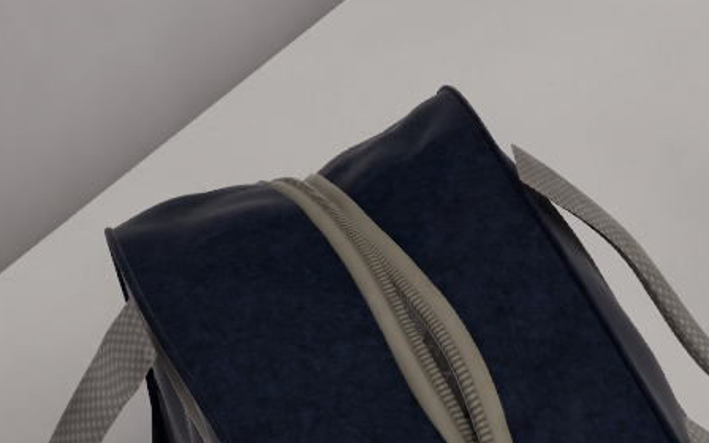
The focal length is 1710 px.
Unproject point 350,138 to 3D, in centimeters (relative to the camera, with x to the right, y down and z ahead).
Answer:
(-0.2, -3.6, 74.2)

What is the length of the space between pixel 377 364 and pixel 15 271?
0.340m

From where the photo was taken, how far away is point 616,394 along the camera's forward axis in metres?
0.393

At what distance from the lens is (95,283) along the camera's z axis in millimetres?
701

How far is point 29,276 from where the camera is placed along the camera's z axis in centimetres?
70.7

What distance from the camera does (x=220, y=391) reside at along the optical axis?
396mm

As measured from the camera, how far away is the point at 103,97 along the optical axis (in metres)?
0.742

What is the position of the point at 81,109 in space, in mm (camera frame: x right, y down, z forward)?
(-115, -47, 735)

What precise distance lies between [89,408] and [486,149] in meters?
0.120

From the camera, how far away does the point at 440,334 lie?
0.401 meters

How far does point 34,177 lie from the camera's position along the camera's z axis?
73.3 cm

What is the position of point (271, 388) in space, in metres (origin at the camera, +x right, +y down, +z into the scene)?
(-0.019, 0.038, 0.395)

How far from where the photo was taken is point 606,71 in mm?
754

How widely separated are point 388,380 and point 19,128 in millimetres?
353

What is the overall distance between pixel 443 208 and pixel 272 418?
7.6 centimetres

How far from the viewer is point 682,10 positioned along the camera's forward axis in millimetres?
776

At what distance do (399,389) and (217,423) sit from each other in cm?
4.2
